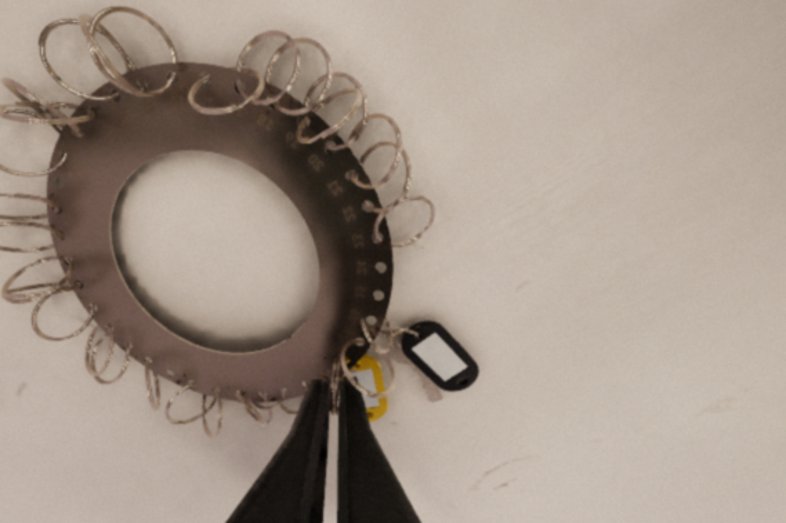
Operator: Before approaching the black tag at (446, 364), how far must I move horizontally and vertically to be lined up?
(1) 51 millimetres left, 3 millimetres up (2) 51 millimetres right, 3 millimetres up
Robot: 2
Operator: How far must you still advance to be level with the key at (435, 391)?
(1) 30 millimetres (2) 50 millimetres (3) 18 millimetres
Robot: 1
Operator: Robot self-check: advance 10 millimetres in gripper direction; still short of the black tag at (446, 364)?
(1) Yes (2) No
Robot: 1
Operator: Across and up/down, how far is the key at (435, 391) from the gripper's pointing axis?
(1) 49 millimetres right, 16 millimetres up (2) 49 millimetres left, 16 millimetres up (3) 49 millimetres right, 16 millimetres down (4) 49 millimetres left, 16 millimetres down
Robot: 3
